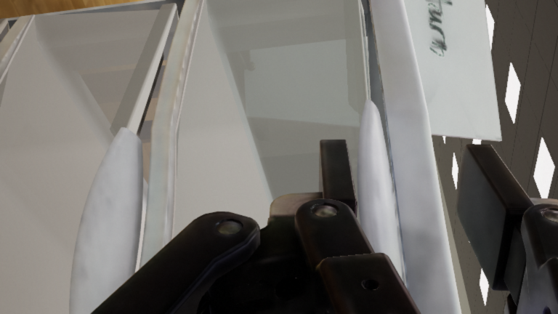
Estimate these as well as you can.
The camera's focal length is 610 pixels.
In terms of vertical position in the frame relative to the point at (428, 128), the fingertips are further down.
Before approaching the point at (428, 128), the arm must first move 1.3 centimeters right and 0.2 centimeters up.
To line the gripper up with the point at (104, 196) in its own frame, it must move 1.3 centimeters down.
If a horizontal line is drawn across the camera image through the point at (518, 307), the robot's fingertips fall above it.
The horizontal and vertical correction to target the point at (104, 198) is 8.7 centimeters left and 1.4 centimeters down.
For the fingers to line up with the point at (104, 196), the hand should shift 8.7 centimeters left.
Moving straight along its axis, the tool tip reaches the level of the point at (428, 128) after 3.0 centimeters.
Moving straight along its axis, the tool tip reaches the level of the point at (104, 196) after 0.9 centimeters.
